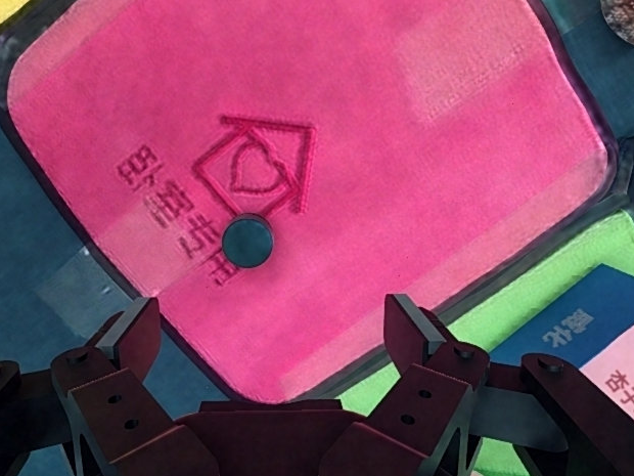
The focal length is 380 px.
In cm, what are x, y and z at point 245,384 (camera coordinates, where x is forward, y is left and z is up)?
(26.9, 5.1, -9.9)

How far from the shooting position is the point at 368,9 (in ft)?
0.701

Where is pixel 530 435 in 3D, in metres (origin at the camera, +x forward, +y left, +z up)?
(0.103, -0.050, -0.047)

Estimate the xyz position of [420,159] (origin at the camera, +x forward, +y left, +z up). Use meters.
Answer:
(0.241, -0.062, 0.050)

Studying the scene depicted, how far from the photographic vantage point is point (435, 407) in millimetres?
78

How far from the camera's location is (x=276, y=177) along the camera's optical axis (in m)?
0.233

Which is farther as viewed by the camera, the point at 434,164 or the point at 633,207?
the point at 633,207

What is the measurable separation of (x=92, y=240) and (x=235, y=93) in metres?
0.129

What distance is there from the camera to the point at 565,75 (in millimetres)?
237

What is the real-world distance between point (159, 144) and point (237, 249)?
80mm

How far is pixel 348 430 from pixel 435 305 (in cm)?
21.3

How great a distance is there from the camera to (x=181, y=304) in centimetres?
24.9

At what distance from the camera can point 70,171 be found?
217mm

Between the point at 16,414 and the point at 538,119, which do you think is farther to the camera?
the point at 538,119

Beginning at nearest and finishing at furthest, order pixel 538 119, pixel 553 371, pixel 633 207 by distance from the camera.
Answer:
1. pixel 553 371
2. pixel 538 119
3. pixel 633 207

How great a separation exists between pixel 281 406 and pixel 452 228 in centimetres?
19.7

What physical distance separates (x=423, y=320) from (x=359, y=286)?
0.133m

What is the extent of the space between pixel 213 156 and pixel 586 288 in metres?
0.250

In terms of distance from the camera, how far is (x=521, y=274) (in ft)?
0.885

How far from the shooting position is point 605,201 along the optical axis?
26.3 centimetres

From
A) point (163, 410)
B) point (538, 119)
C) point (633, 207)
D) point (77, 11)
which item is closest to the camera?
point (163, 410)

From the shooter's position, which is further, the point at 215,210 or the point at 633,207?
the point at 633,207

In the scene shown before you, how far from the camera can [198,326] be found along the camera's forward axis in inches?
10.00
